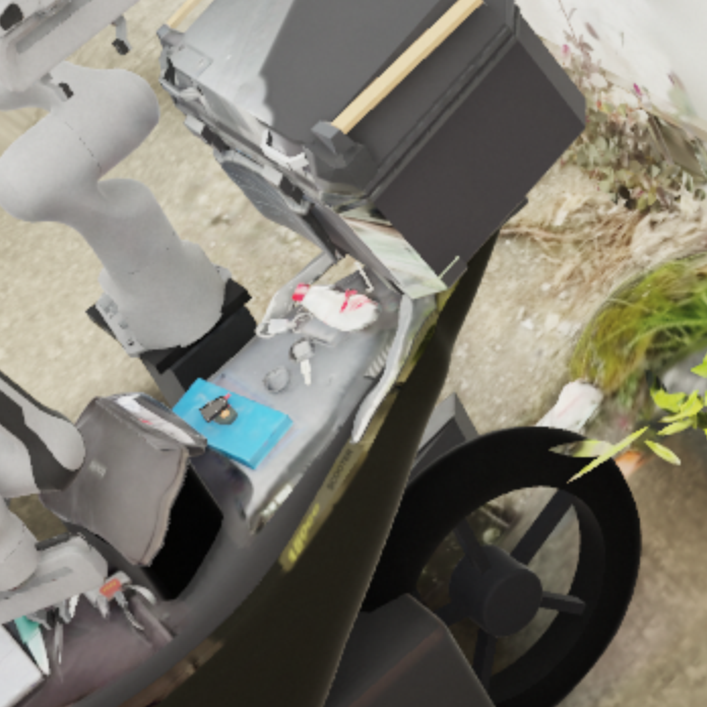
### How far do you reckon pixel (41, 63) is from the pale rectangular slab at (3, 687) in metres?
about 0.82 metres

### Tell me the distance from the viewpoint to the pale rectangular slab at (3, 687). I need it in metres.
about 3.69 metres

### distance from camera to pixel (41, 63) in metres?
about 3.41 metres

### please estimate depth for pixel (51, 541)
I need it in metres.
about 3.62 metres

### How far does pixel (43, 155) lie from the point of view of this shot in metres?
about 3.79 metres

